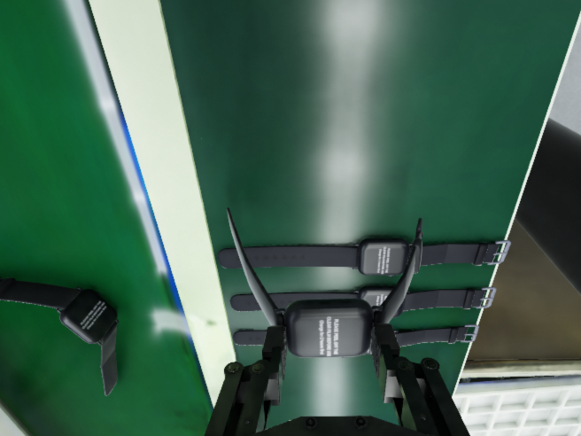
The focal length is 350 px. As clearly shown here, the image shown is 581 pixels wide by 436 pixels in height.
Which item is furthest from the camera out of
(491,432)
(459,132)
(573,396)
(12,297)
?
(491,432)

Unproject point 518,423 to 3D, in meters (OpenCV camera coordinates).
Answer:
(0.429, 0.383, 0.627)

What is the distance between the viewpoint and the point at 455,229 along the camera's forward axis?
0.282 meters

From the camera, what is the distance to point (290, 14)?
0.210m

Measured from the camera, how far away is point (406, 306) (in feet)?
1.056

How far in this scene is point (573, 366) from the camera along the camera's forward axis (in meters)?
0.559

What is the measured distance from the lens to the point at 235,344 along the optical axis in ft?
1.235

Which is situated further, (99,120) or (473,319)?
(473,319)

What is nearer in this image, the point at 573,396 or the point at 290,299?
the point at 290,299

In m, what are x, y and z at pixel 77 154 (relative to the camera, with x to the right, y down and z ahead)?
(-0.153, -0.046, 0.272)

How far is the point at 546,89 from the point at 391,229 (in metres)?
0.142

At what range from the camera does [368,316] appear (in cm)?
16.1

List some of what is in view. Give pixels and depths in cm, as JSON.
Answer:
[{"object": "black smartwatch", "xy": [328, 324], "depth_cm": 16.4}]

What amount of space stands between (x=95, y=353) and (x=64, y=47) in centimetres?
30.9

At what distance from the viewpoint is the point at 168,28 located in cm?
22.0

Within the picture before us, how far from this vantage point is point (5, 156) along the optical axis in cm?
27.7

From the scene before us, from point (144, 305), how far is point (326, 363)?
19.7cm

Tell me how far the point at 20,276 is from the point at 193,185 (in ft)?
0.653
